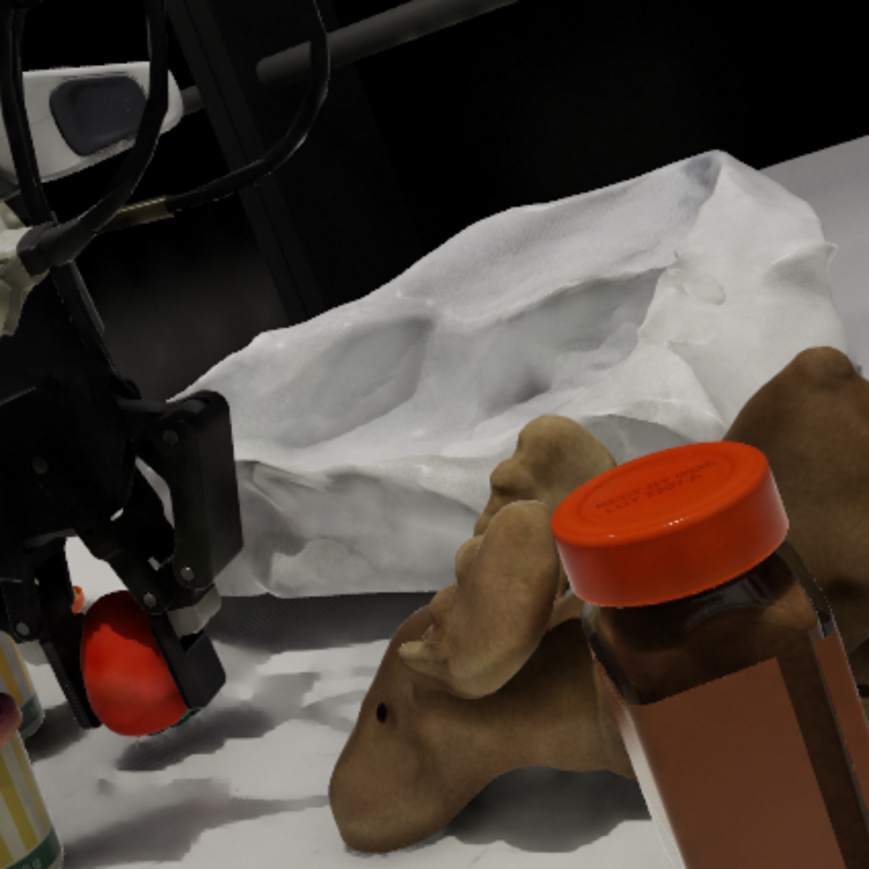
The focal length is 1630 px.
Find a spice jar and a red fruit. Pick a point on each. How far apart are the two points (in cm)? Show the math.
Spice jar: pixel (761, 663), depth: about 31.1 cm
Red fruit: pixel (115, 656), depth: about 55.3 cm
Difference across the image: about 14.5 cm
Depth difference = 55.3 - 31.1 = 24.2 cm
Total distance = sqrt(difference across the image^2 + depth difference^2) = sqrt(14.5^2 + 24.2^2) = 28.2 cm
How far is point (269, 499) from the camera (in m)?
0.587
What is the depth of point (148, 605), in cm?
54.0
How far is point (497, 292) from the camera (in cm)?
75.6
